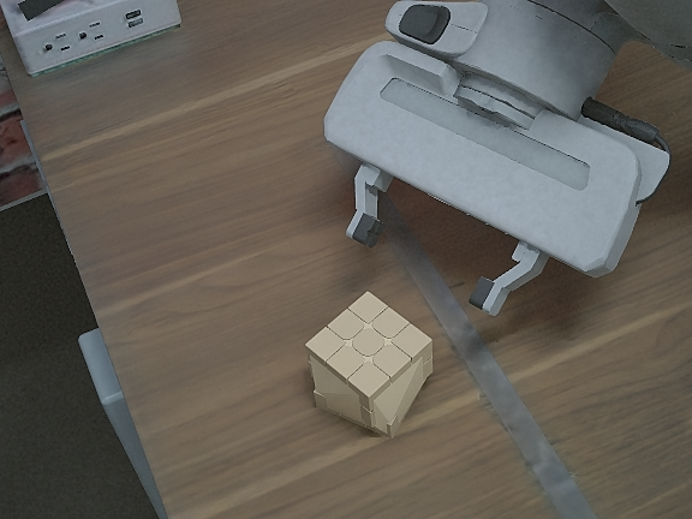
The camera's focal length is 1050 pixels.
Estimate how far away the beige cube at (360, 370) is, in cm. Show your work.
Physical size ≈ 7.6 cm
Edge pixels: (335, 414), (395, 312)
Apparent size = √((395 − 335)² + (414 − 312)²) = 118 px
Depth = focal length × physical size / apparent size = 1050 × 7.6 / 118 = 67.6 cm
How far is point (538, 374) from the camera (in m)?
0.672
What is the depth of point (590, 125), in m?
0.604
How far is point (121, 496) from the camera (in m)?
1.608
